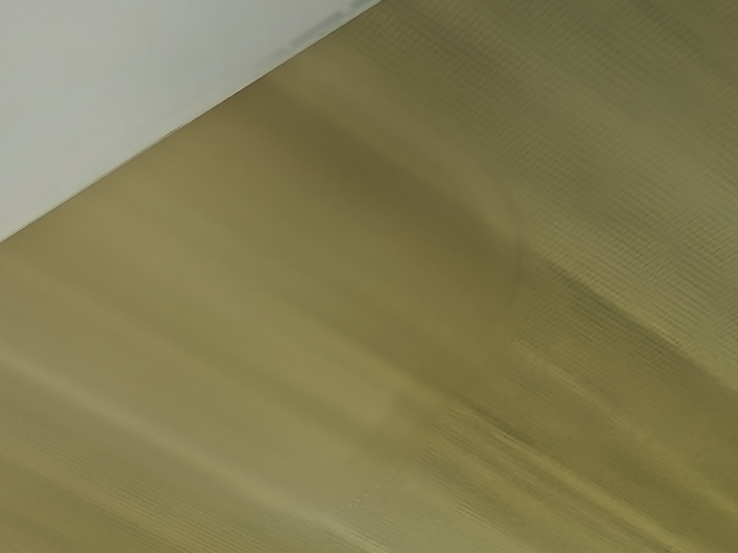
### What's the camera depth reading for point x=24, y=133?
8.1 inches.

### the depth at point x=366, y=7?
7.5 inches.

### Looking at this photo, what's the depth of point x=170, y=74?
7.8 inches.

### Say the depth of point x=122, y=70.
7.8 inches.

### At what distance from the camera does point x=63, y=130 appear?
8.1 inches.

### Judging from the image, how far is point x=24, y=133 from point x=78, y=89?
0.5 inches.

### Compute the depth of point x=158, y=24 in camera coordinates.
7.7 inches.

### Find the depth of point x=78, y=89.
7.9 inches.

